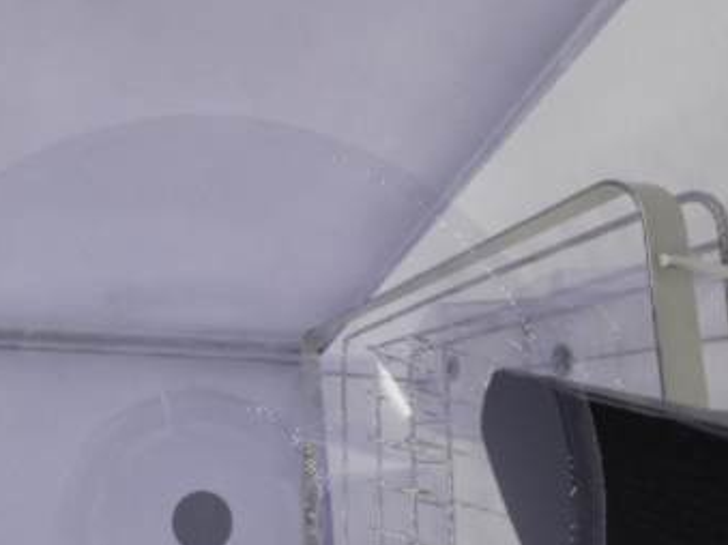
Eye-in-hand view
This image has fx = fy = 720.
[INFO] which nearer the point at x=419, y=1 vs the wire dish rack at x=668, y=325: The wire dish rack at x=668, y=325
[INFO] lens-to-point at x=660, y=43 distance: 42.2 cm
[INFO] the point at x=675, y=320 compared to the point at x=374, y=86, nearer: The point at x=675, y=320
[INFO] the wire dish rack at x=668, y=325 ↔ the point at x=419, y=1 distance: 30.2 cm
[INFO] the point at x=351, y=54-the point at x=681, y=224 closer to camera: The point at x=681, y=224
[INFO] 3D dist the point at x=681, y=224 to the point at x=486, y=20: 28.7 cm
[INFO] lens-to-point at x=486, y=20 distance: 49.7 cm
[INFO] Distance (the point at x=374, y=86, the point at x=351, y=54): 4.0 cm
